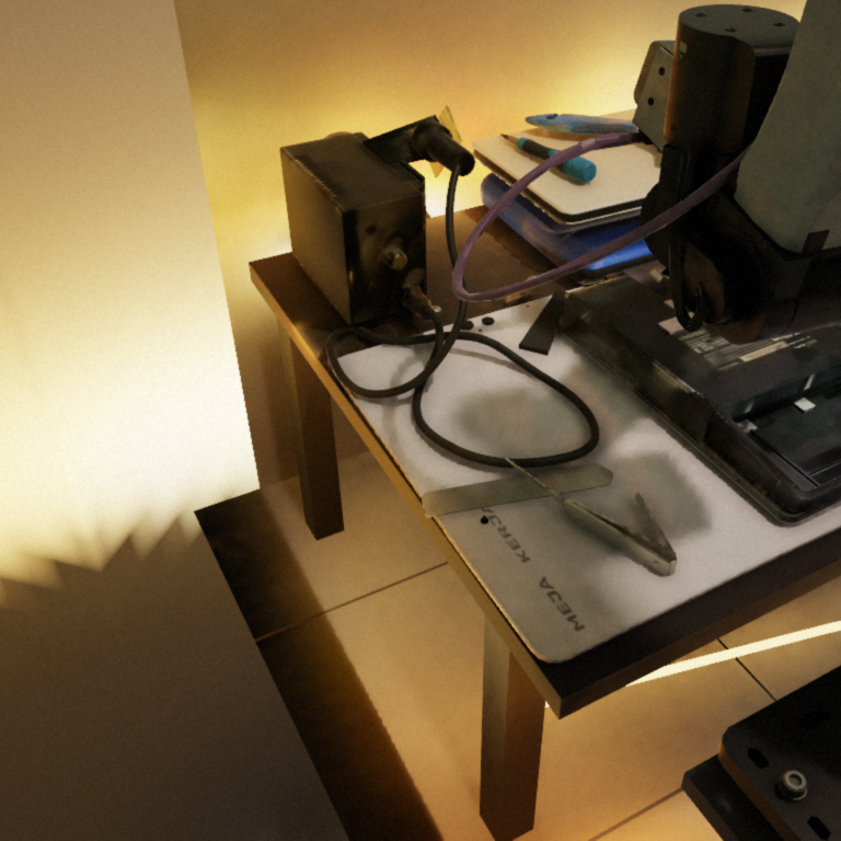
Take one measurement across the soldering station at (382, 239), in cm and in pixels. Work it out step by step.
Real size ≈ 13.8 cm
Opposite edges: (370, 137), (391, 314)
Apparent size = √((391 - 370)² + (314 - 137)²) = 178 px
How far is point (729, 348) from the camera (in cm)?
63.8
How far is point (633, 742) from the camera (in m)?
0.783
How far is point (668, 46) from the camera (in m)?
0.584
